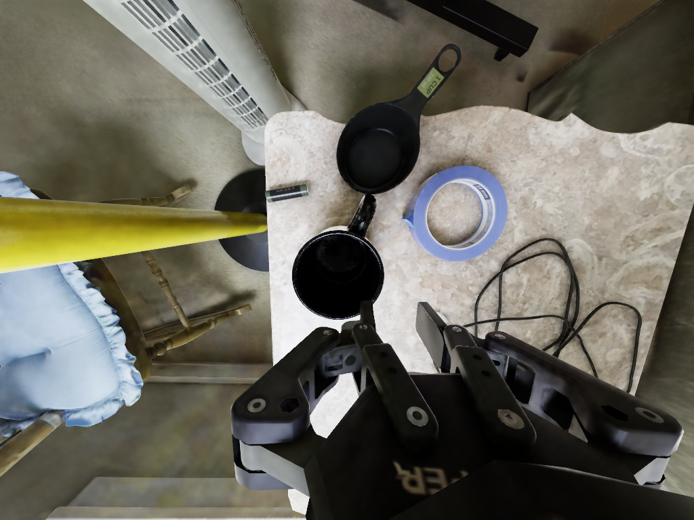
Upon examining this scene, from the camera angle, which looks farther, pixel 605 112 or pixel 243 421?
pixel 605 112

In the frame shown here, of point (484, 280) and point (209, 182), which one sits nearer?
point (484, 280)

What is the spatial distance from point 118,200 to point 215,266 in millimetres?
340

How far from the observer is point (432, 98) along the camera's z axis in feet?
2.50

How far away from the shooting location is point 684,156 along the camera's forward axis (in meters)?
0.28

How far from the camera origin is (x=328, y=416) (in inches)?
13.69

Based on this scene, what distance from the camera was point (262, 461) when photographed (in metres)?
0.07

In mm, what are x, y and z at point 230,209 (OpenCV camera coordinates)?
(-391, -170, 784)

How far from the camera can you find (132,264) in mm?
864

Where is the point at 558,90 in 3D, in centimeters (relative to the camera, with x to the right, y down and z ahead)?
(58.5, -46.9, 64.3)

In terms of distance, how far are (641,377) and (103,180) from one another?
1445 millimetres

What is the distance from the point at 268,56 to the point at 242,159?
12.80 inches

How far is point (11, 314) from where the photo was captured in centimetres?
42.4

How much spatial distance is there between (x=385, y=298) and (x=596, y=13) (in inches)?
45.56

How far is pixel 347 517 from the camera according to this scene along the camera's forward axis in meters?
0.05

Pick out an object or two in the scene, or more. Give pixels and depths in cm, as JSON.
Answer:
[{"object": "black mug", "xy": [319, 283], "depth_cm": 27.8}, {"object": "blue tape roll", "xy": [491, 216], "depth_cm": 26.9}, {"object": "black cable", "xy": [568, 262], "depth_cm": 29.7}, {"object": "battery", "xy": [281, 193], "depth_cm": 27.1}, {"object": "black measuring cup", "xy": [368, 164], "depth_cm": 27.6}]

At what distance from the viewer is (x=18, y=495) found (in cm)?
49.9
